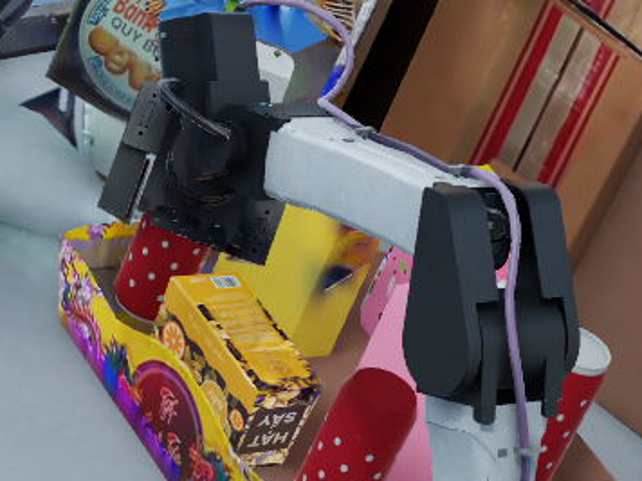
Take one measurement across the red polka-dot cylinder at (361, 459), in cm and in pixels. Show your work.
Real size ≈ 5.7 cm
Opposite edges: (315, 436), (389, 473)
Size in pixels = sqrt((389 - 315)^2 + (473 - 436)^2) = 83 px
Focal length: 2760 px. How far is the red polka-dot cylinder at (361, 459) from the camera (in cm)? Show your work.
Depth = focal length * real size / size in pixels = 2760 * 5.7 / 83 = 189.5 cm
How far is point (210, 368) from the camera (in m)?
2.00
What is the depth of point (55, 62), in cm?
242.6
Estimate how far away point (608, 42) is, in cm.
220.0
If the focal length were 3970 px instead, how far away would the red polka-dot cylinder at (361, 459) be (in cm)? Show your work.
Depth = focal length * real size / size in pixels = 3970 * 5.7 / 83 = 272.6 cm
